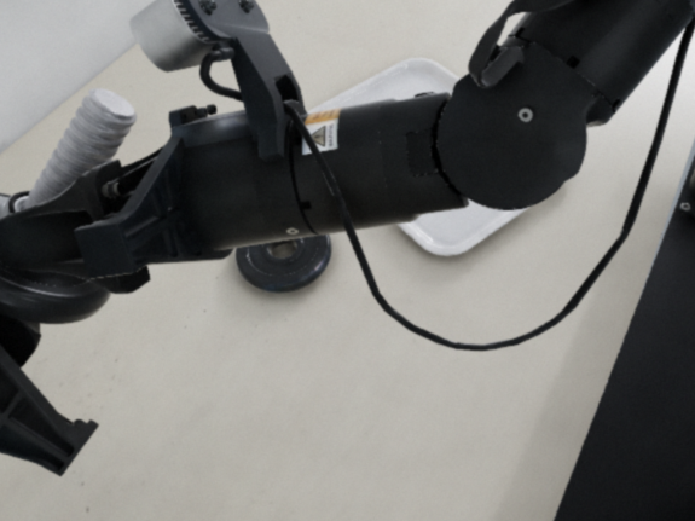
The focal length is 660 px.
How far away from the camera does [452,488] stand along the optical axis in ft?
1.64

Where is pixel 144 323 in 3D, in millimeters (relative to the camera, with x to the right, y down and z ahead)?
(-185, 57, 617)

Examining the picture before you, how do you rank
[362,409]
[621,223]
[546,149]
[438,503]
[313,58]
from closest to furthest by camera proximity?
1. [546,149]
2. [438,503]
3. [362,409]
4. [621,223]
5. [313,58]

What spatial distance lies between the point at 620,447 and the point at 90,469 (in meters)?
0.40

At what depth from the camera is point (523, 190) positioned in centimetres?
26.1

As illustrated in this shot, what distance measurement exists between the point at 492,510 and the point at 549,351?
0.14 meters

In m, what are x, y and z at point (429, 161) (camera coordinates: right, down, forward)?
(0.034, -0.041, 0.272)

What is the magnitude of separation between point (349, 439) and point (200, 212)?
0.958ft

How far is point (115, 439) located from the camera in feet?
1.81

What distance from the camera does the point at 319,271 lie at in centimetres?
62.1

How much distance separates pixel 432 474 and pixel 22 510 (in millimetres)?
312

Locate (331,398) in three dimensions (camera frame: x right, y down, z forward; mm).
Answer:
(-13, 113, 555)

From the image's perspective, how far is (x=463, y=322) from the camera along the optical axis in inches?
23.06

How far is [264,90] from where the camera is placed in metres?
0.28

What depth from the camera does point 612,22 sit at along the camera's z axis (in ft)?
0.82

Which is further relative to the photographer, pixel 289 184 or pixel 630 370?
pixel 630 370

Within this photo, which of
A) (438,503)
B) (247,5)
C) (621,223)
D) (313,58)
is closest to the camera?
(247,5)

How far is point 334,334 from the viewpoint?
0.59m

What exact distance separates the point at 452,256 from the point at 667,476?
0.853 ft

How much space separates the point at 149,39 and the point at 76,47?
2.098ft

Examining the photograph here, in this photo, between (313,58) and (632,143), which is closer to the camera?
(632,143)

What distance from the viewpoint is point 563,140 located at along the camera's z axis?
0.25 meters

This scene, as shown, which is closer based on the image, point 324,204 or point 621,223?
point 324,204
